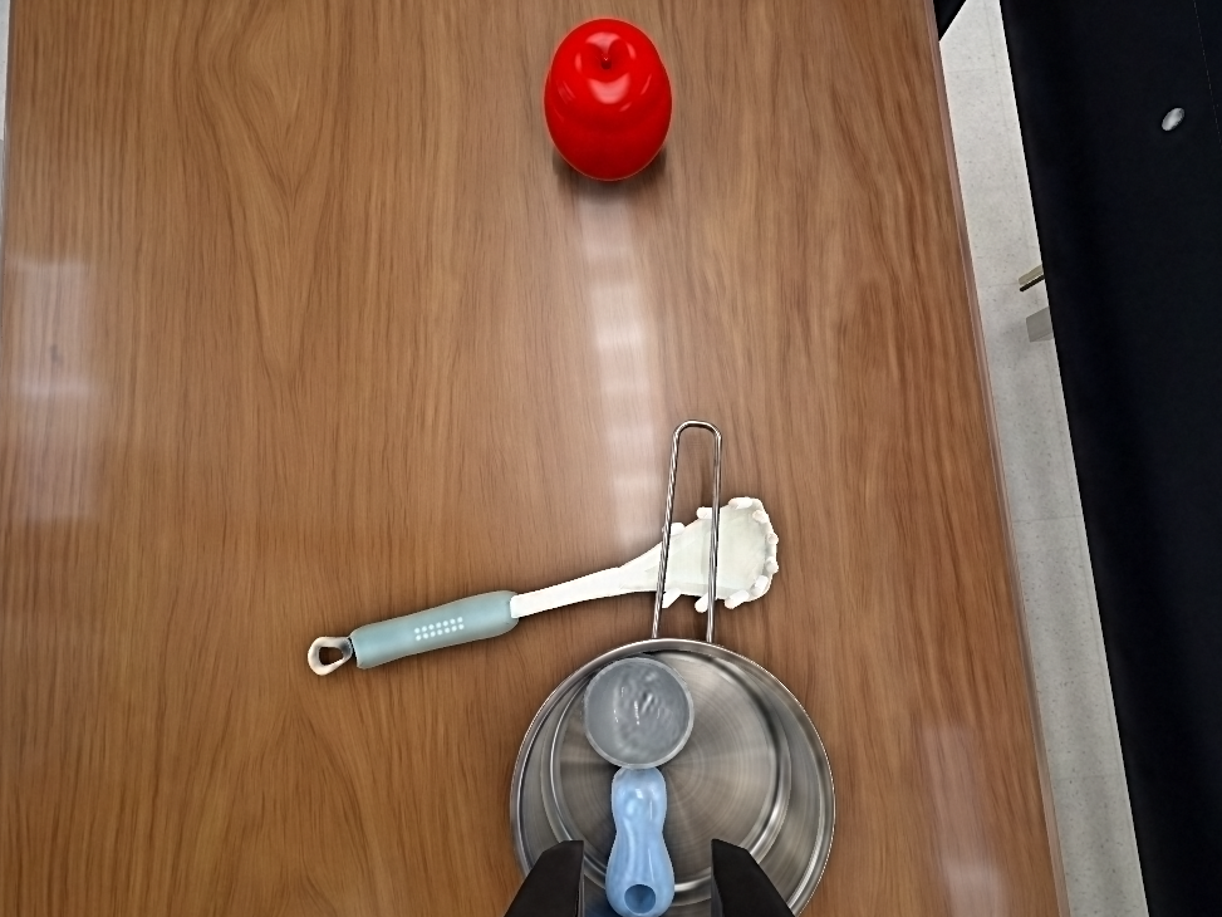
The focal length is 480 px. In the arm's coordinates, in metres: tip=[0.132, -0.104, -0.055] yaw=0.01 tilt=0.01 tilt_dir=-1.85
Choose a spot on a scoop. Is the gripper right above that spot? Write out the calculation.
Scoop: pixel (649, 716)
Spot straight below the gripper: (642, 832)
Offset right in the image ≈ 0.003 m
Offset up in the image ≈ 0.028 m
Image right, in the arm's axes = (cos(yaw), sin(yaw)) = (cos(0.01), sin(0.01)) = (1.000, 0.010)
Image up, in the arm's axes = (-sin(yaw), cos(yaw)) = (-0.010, 1.000)
Move = offset right × image right + offset up × image up = 0.003 × (1.000, 0.010) + 0.028 × (-0.010, 1.000) = (0.003, 0.028) m
Goal = tip + move = (0.132, -0.104) + (0.003, 0.028) = (0.135, -0.076) m
Distance to move = √(0.003² + 0.028²) = 0.028 m
Lined up (within 0.02 m)? 0.028 ≥ 0.02, so no
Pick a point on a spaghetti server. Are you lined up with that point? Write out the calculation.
Spaghetti server: pixel (451, 632)
Spot straight below the gripper: (642, 832)
Offset right in the image ≈ -0.065 m
Offset up in the image ≈ 0.058 m
Image right, in the arm's axes = (cos(yaw), sin(yaw)) = (cos(0.01), sin(0.01)) = (1.000, 0.010)
Image up, in the arm's axes = (-sin(yaw), cos(yaw)) = (-0.010, 1.000)
Move = offset right × image right + offset up × image up = -0.065 × (1.000, 0.010) + 0.058 × (-0.010, 1.000) = (-0.066, 0.057) m
Goal = tip + move = (0.132, -0.104) + (-0.066, 0.057) = (0.066, -0.047) m
Distance to move = √((-0.066)² + 0.057²) = 0.087 m
Lined up (within 0.02 m)? 0.087 ≥ 0.02, so no
